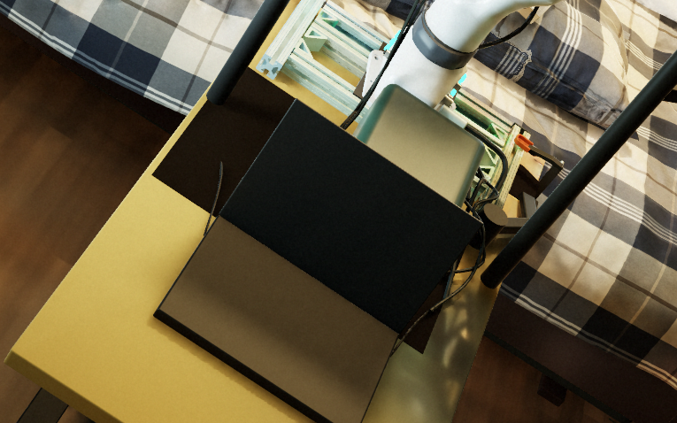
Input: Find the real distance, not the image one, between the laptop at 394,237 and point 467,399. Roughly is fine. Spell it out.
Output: four feet
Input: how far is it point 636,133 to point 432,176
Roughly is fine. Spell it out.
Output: three feet
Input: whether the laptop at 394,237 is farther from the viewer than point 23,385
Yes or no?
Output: no
